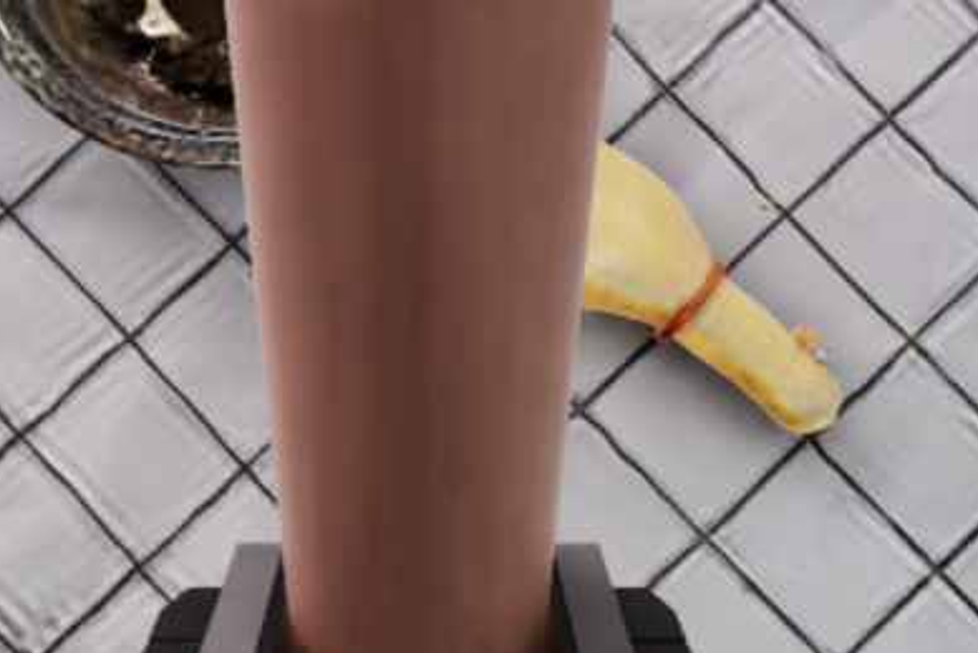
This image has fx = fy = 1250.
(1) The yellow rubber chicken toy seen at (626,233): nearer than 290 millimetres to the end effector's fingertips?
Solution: Yes
